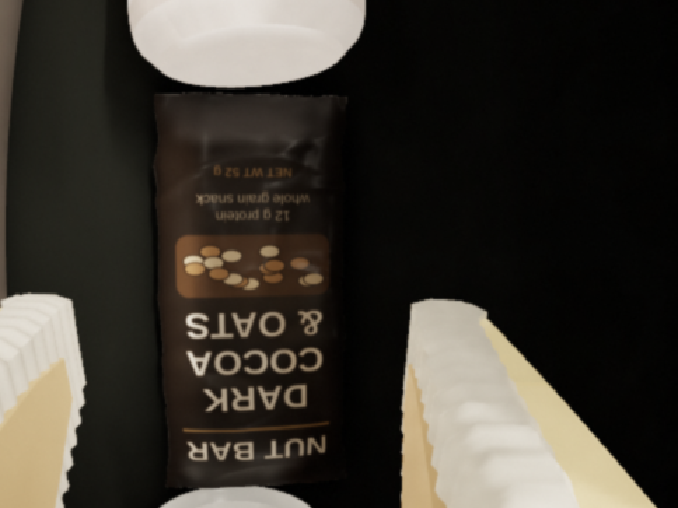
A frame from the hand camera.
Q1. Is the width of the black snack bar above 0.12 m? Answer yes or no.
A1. no

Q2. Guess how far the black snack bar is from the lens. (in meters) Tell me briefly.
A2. 0.156 m or so.

